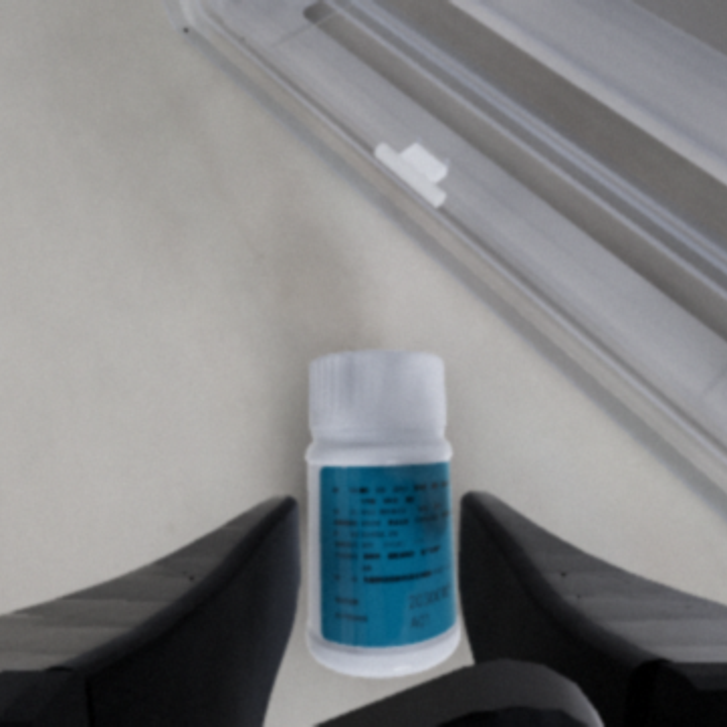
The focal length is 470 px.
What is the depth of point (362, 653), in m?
0.10
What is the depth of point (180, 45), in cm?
22.9
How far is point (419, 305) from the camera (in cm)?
17.5
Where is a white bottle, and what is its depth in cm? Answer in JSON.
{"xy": [366, 616], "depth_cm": 9.9}
